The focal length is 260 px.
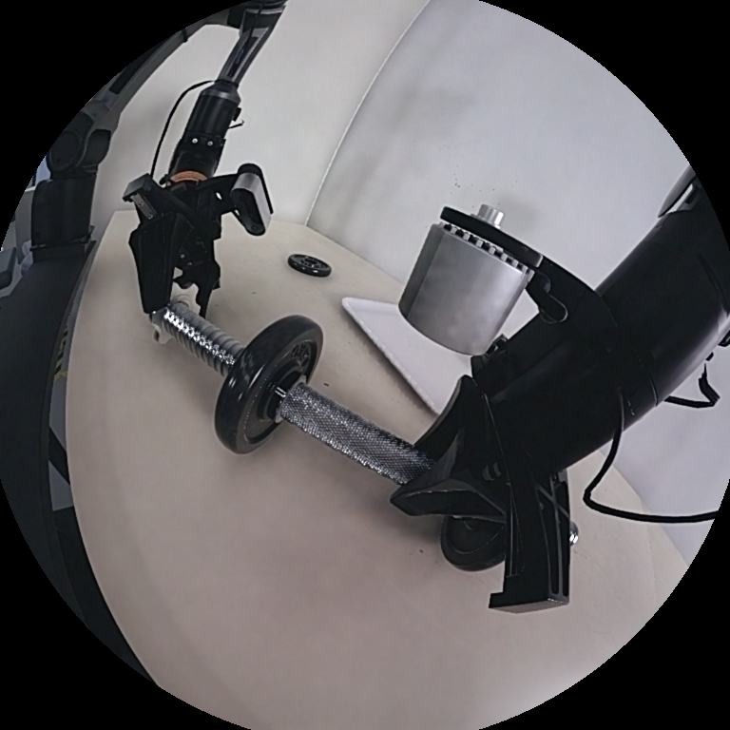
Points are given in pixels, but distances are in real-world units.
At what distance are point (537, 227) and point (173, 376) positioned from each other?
0.69 metres

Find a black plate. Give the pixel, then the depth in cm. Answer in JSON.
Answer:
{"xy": [276, 359], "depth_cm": 11.6}

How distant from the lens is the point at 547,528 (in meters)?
0.06

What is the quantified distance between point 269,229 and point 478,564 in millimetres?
834

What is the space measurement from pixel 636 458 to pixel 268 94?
139.9cm

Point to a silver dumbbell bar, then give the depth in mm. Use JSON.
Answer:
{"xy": [329, 431], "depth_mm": 137}

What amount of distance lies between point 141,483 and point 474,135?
870mm

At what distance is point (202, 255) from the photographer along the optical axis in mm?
205

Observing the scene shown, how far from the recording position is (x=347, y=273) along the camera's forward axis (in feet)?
1.89

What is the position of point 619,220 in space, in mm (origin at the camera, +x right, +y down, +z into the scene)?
(544, -308, 311)

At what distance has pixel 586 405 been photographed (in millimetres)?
67

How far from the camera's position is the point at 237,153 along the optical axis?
21.87 inches

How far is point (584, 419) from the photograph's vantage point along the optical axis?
6.8 centimetres

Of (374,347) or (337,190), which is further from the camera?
(337,190)

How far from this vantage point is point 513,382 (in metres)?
0.08

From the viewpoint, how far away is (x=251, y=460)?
15.6 cm

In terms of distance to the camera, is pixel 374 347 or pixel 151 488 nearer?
pixel 151 488

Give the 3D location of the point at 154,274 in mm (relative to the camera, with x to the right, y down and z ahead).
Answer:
(-156, -67, 143)

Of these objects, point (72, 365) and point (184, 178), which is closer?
point (72, 365)
